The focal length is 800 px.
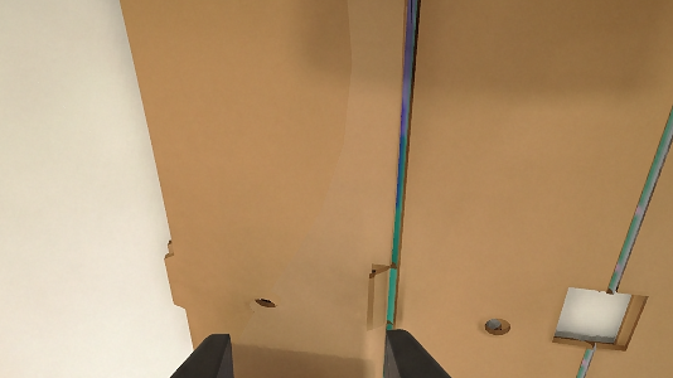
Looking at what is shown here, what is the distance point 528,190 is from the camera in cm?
28.5

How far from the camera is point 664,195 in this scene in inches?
10.89

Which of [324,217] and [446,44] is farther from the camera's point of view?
[324,217]

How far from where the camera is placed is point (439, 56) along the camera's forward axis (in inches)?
9.94

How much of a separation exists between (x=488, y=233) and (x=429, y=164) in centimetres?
4.0

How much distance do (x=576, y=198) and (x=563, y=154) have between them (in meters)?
0.021

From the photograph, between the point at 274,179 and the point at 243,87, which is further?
the point at 274,179

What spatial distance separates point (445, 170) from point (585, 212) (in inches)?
2.10

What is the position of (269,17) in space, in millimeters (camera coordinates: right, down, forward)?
(-21, -54, 251)

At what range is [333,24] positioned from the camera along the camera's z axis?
0.822 feet

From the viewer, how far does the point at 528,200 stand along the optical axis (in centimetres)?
28.9

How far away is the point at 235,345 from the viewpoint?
381 mm

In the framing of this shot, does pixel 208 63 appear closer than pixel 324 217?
Yes

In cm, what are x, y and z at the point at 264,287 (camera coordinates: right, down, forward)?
(-3.1, 4.3, 34.7)

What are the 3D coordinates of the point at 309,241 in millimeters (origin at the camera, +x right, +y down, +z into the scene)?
(-11, 21, 322)

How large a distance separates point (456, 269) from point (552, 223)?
0.045 meters

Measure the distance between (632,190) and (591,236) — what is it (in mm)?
26

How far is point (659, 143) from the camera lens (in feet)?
0.855

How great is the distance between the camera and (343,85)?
0.266 m

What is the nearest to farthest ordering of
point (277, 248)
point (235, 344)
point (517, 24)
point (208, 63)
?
point (517, 24)
point (208, 63)
point (277, 248)
point (235, 344)

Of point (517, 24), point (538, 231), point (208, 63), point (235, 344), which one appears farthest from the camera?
point (235, 344)

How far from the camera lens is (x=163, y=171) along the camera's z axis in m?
0.304

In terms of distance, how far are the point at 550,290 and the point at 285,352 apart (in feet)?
0.423
